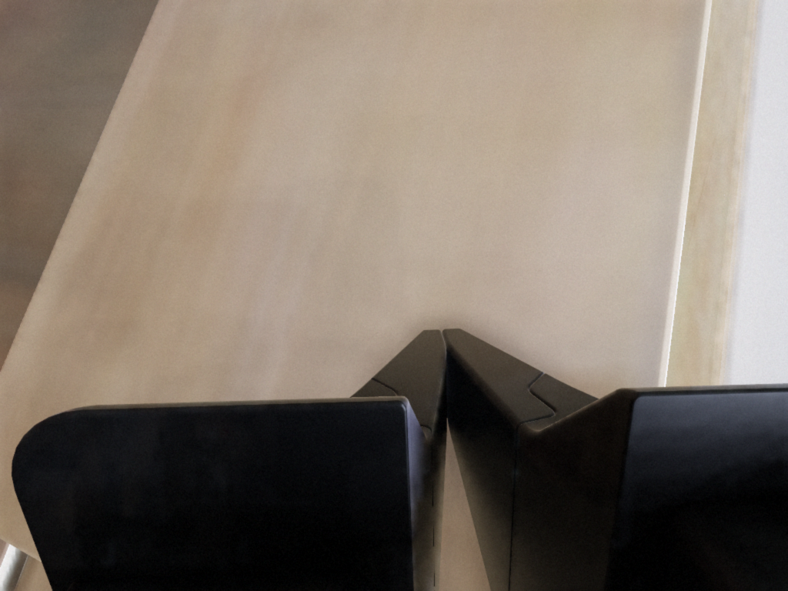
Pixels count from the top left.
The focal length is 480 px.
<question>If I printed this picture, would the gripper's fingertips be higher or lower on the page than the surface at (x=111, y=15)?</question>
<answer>The gripper's fingertips are lower in the picture.</answer>
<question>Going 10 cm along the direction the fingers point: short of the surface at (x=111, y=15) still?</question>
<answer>Yes.</answer>
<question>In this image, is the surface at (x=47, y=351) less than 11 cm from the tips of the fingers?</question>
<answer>No.</answer>
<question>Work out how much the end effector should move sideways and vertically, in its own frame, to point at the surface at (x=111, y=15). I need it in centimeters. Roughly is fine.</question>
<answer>The in-plane displacement from the gripper axis to the surface at (x=111, y=15) amounts to 18 cm to the left and 11 cm up.</answer>
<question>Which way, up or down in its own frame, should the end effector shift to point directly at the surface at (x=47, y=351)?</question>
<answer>In the gripper's frame, pointing straight at the surface at (x=47, y=351) requires the gripper to move down.</answer>
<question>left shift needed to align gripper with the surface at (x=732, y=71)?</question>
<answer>No.</answer>
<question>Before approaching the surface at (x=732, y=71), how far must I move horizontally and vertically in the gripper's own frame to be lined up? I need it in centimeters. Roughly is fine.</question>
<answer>To center the surface at (x=732, y=71) on the tool axis, the gripper moves 14 cm to the right and 7 cm up.</answer>
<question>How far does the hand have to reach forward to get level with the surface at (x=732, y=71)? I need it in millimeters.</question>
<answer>Roughly 141 mm.</answer>
